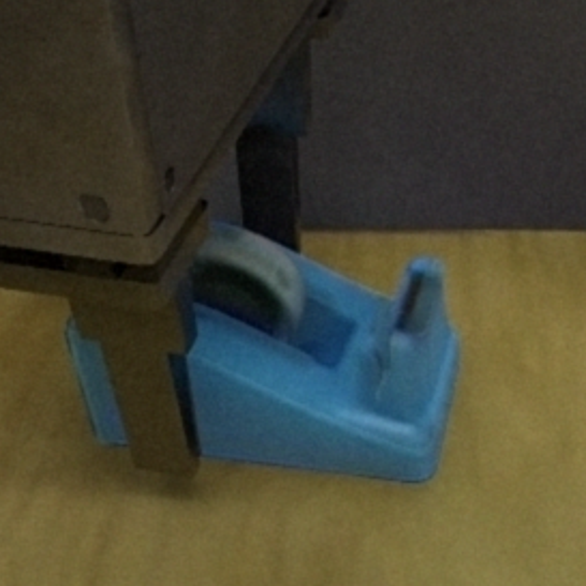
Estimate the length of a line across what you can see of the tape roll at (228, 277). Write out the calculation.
True span ≈ 2.2 cm
Opposite edges: (234, 318), (269, 242)
Apparent span = √((269 - 234)² + (318 - 242)²) = 84 px
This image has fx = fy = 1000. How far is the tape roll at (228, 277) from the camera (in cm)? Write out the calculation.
Distance = focal length · true span / apparent span = 1000 · 2.2 / 84 = 26.2 cm
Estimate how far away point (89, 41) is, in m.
0.137
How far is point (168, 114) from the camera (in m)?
0.158
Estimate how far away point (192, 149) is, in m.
0.170
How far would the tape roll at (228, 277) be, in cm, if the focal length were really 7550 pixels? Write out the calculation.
Distance = focal length · true span / apparent span = 7550 · 2.2 / 84 = 197.7 cm
